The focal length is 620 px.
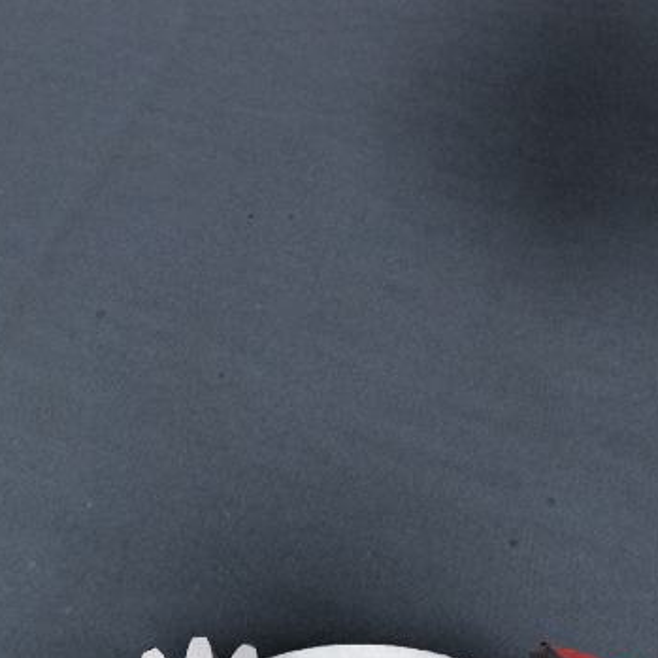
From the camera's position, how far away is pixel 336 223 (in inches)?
8.11

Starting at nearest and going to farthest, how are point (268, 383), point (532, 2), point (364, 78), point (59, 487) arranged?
point (59, 487), point (268, 383), point (364, 78), point (532, 2)

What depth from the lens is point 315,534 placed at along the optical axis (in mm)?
142

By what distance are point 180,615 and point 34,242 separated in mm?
126

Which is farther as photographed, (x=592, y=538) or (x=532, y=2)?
(x=532, y=2)

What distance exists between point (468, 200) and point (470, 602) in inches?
5.12

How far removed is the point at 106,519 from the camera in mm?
140

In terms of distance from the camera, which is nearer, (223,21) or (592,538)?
(592,538)

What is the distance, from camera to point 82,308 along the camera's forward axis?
17.9 centimetres

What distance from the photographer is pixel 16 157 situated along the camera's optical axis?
0.216 meters

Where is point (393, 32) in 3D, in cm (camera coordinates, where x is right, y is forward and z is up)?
(2.3, 27.1, 11.3)

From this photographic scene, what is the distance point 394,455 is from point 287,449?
27 millimetres

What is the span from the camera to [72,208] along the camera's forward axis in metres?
0.203

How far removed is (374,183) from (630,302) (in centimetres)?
8.7

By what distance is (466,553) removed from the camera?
14.2 centimetres

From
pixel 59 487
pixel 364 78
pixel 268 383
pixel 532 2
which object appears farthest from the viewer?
pixel 532 2

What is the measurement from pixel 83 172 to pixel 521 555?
0.588 feet

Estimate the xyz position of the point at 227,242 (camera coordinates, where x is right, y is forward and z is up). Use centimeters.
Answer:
(-3.3, 19.8, 2.5)

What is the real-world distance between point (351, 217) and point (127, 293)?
0.245 feet

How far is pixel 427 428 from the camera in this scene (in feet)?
0.533

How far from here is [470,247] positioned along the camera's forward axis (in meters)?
0.203

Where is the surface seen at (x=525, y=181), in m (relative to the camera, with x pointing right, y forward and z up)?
(0.063, 0.223, 0.046)
